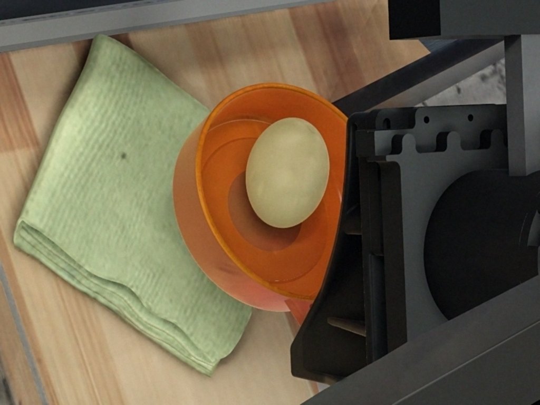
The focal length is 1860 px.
Q: What's the minimum gripper opening that fits around the yellow potato? Measure in mm.
A: Around 33 millimeters, I'd say.
